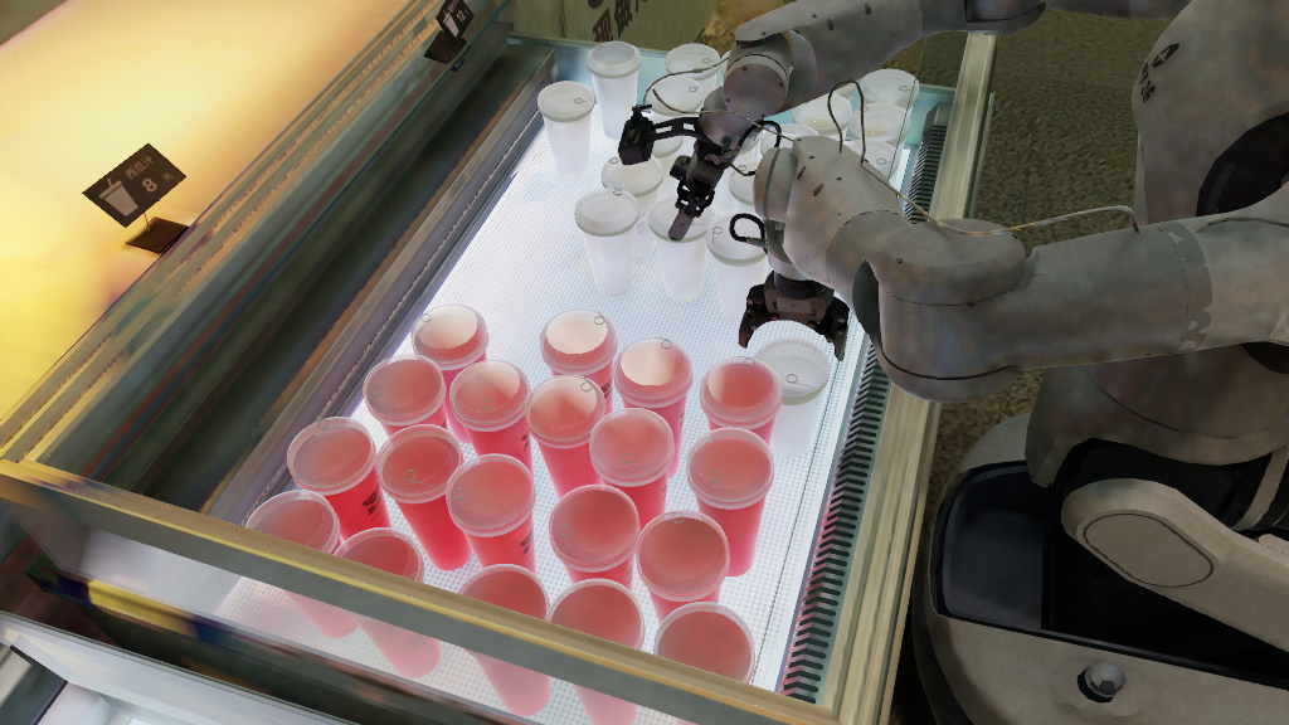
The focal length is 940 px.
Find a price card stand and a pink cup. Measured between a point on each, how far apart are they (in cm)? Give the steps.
Price card stand: pixel (125, 181), depth ≈ 102.0 cm
Pink cup: pixel (487, 482), depth ≈ 96.2 cm
Offset across the image ≈ 51.5 cm
Depth offset = 102.0 - 96.2 = 5.8 cm
Distance = sqrt(offset across the image^2 + depth offset^2) = sqrt(51.5^2 + 5.8^2) = 51.8 cm
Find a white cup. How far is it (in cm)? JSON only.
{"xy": [603, 209], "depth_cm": 131.6}
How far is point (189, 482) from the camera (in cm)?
109.5
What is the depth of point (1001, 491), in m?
1.48
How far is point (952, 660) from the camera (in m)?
1.30
